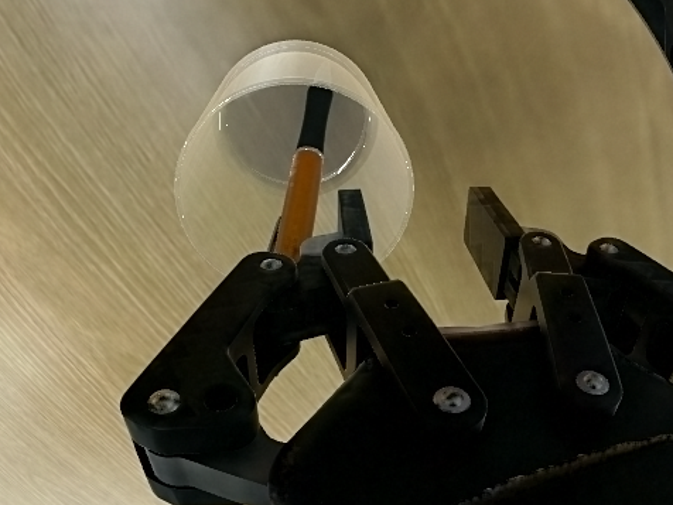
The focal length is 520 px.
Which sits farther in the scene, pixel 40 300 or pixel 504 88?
pixel 40 300

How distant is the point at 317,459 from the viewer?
7.7cm

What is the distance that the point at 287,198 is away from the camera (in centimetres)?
19.5

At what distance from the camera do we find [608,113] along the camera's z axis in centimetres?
25.6

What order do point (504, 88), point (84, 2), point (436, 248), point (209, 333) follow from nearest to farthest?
point (209, 333) → point (84, 2) → point (504, 88) → point (436, 248)

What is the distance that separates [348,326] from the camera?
0.371 feet

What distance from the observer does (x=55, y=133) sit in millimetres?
242

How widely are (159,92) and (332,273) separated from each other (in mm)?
166

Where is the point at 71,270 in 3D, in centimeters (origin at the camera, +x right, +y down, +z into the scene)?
(-16.0, 1.3, 28.7)

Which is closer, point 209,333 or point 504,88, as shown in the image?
point 209,333

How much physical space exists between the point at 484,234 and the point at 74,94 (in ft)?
0.679

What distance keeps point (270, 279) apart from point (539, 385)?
62 millimetres

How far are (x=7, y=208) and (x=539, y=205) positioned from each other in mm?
310

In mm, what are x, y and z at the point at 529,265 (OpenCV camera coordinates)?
(47, 4, 121)

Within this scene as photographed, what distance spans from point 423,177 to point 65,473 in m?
0.399

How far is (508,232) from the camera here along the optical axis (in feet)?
0.463

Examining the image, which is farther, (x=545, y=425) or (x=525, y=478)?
(x=545, y=425)

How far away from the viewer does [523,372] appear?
93 millimetres

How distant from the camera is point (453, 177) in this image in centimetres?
27.1

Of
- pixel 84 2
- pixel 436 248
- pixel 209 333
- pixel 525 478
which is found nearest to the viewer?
pixel 525 478

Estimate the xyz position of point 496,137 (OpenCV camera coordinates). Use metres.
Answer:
(0.085, -0.059, 0.260)

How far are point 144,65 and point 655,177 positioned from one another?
29.9 centimetres

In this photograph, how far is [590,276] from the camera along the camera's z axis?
0.126 m
